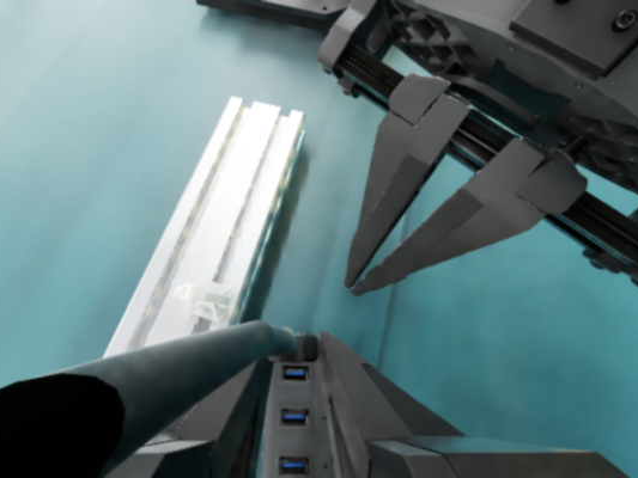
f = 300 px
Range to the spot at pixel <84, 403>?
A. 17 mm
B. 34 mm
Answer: A
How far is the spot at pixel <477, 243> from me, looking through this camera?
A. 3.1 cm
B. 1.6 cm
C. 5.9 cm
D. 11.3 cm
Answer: D
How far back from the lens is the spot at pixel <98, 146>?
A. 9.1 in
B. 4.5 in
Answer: A
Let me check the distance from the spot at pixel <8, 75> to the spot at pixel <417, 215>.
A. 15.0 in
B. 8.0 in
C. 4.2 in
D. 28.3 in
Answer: A
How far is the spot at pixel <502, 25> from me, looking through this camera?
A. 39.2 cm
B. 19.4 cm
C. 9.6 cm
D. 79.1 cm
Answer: C
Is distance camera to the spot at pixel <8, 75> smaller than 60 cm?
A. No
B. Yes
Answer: B
